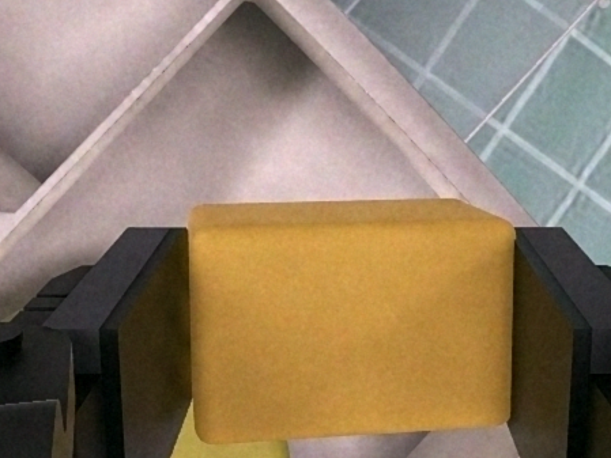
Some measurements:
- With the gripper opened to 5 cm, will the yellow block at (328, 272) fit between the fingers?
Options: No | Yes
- Yes
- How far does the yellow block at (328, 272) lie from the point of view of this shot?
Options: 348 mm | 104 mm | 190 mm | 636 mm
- 104 mm
